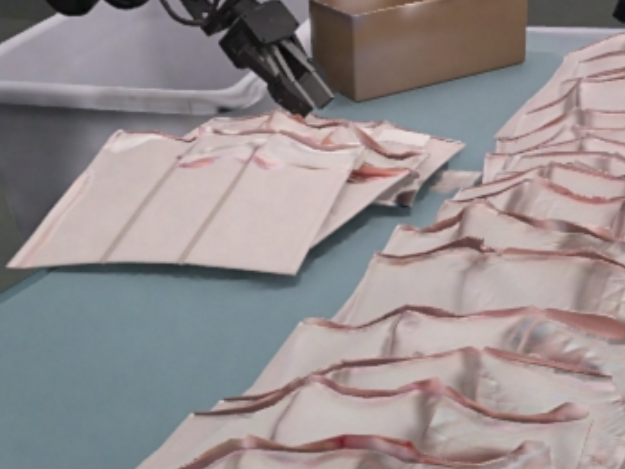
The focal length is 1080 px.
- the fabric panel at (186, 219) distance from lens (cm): 106.2
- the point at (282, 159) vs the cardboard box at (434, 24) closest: point at (282, 159)
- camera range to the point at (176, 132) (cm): 174.5
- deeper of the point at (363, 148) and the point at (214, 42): point at (214, 42)
